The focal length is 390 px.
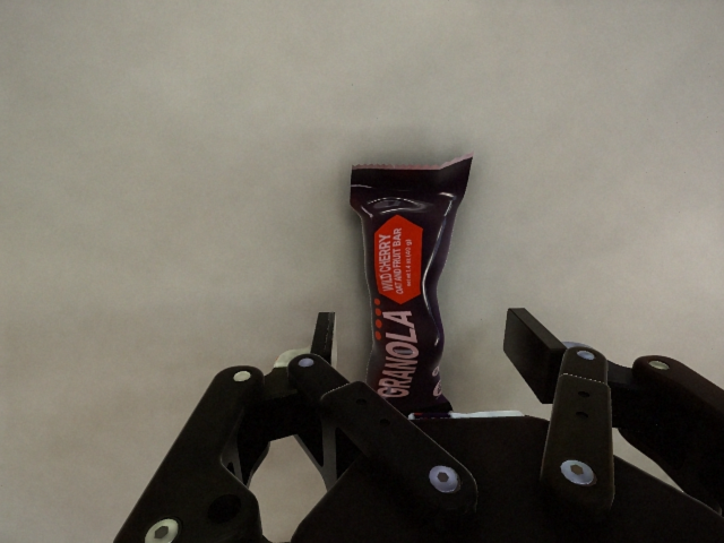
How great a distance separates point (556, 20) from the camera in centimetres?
14.1

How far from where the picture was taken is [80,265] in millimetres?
181

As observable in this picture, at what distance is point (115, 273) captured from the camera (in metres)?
0.184

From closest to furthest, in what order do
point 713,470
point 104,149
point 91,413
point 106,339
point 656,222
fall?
point 713,470, point 104,149, point 656,222, point 106,339, point 91,413

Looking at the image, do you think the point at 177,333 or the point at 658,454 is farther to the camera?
the point at 177,333

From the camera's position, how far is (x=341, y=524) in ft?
0.231

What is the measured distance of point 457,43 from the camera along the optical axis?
0.471 feet

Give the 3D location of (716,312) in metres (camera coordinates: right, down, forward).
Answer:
(0.188, 0.022, 0.204)

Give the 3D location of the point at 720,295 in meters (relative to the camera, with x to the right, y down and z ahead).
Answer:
(0.186, 0.013, 0.199)

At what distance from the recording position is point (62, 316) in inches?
7.64

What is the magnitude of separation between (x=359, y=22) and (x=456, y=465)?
0.475ft

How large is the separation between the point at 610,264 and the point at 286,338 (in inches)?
6.58

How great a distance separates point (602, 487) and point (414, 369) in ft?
0.386

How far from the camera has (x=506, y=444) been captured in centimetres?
8.9

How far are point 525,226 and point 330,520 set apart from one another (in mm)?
150

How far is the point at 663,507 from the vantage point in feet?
0.239

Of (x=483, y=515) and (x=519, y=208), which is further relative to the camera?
(x=519, y=208)

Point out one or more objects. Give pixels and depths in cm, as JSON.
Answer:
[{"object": "purple snack bar", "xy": [407, 264], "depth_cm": 16.2}]
